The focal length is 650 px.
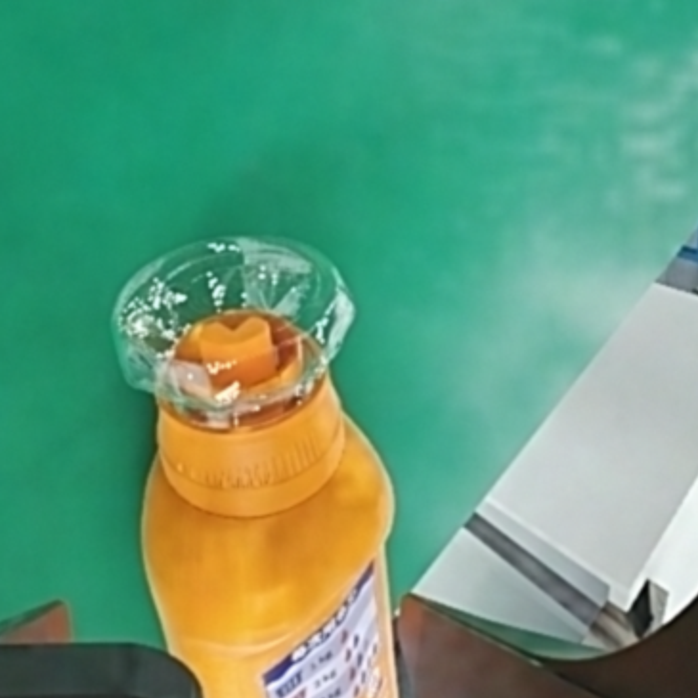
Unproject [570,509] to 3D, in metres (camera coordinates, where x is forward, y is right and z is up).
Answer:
(1.171, 0.345, -0.245)

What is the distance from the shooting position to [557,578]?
3.898ft

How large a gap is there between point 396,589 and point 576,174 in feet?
0.883

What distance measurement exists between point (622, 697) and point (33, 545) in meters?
0.176

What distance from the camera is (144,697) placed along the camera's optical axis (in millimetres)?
37

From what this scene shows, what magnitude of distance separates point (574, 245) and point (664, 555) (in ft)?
3.151

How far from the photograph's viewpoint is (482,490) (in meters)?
0.474

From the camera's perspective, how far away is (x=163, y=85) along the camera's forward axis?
16.4 cm

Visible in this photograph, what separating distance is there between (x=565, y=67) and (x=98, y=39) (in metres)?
0.257

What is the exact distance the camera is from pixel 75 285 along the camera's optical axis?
0.562ft

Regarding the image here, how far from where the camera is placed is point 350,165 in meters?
0.237

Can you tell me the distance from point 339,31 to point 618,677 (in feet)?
0.620

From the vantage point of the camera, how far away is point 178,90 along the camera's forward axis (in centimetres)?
16.9

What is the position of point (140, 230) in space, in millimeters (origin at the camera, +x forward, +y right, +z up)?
(179, -61, 35)

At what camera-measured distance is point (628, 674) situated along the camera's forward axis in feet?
0.258

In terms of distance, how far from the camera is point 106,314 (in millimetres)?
183

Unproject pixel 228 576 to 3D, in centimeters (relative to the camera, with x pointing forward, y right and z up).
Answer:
(18.4, -3.4, -6.0)
